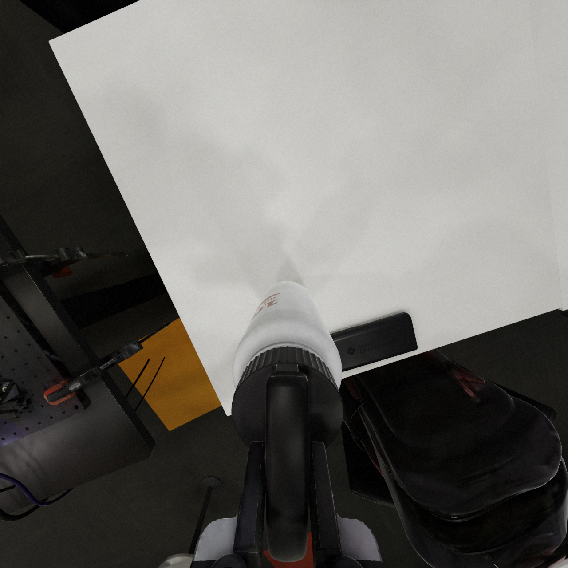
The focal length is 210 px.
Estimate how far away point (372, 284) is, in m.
0.42
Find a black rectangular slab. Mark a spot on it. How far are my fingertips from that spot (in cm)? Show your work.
Where the fingertips would meet: pixel (286, 457), depth: about 10.0 cm
Black rectangular slab: pixel (382, 345), depth: about 42.5 cm
Ahead = object depth - fingertip depth = 42.5 - 10.0 = 32.5 cm
Right of the fingertips: about 20.0 cm
Down from the fingertips: about 4.3 cm
Distance = sqrt(ahead^2 + right^2 + down^2) = sqrt(32.5^2 + 20.0^2 + 4.3^2) = 38.4 cm
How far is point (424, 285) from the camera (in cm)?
42.4
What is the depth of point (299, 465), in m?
0.08
